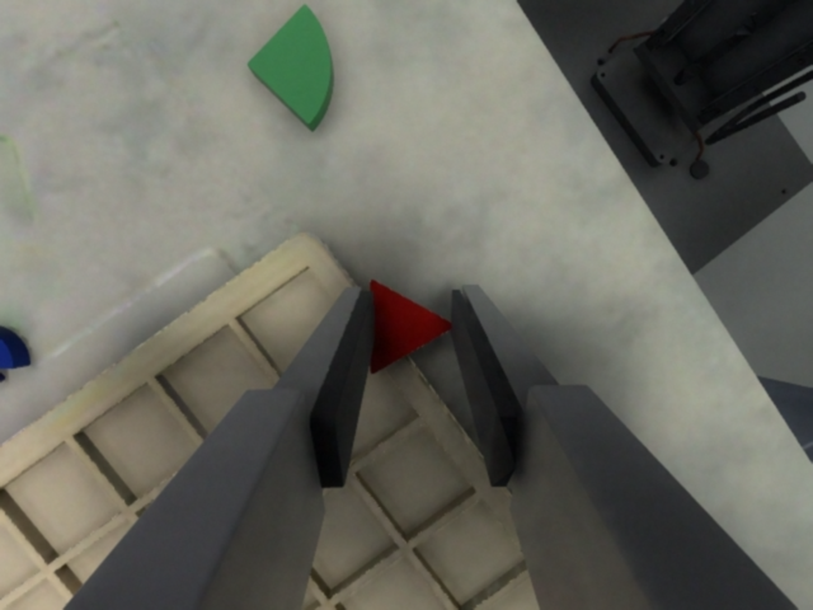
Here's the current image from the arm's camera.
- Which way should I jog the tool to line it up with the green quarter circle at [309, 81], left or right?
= left
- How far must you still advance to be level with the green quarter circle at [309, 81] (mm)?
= 36
